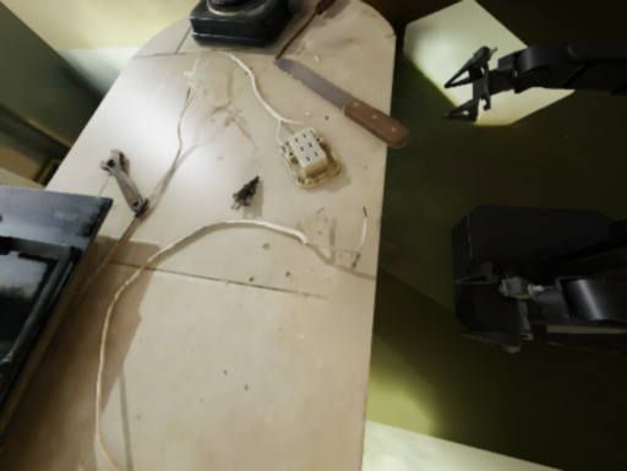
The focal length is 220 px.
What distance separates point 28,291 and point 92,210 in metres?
0.125

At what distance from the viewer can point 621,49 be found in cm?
44.8

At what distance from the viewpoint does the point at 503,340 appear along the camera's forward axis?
0.357 metres

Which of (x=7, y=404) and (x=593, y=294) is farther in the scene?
(x=593, y=294)

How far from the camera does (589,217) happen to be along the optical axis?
1.023m

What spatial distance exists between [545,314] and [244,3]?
0.777 m

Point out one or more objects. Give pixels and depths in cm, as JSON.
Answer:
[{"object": "long screwdriver", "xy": [320, 5], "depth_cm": 46.6}, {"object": "black gas hob", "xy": [75, 225], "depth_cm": 31.9}, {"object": "cream socket block", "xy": [316, 155], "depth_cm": 32.3}, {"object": "adjustable wrench", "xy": [118, 166], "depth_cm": 40.8}, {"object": "knife", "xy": [364, 117], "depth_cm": 34.3}, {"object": "white cord", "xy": [136, 215], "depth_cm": 36.4}]

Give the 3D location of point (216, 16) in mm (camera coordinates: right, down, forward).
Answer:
(-203, -456, 467)

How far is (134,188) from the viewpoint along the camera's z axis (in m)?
0.385

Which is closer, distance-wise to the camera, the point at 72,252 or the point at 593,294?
the point at 72,252

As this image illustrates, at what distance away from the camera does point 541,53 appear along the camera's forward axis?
47.8 centimetres

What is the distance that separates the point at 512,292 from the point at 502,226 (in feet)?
3.216

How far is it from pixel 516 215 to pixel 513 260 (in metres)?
0.233

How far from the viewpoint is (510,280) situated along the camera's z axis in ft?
1.092

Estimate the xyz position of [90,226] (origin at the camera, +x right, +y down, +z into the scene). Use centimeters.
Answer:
(-31.4, -1.3, 31.4)

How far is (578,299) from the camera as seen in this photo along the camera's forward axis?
33.2 cm

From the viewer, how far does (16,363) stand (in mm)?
254

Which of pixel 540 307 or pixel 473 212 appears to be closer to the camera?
pixel 540 307
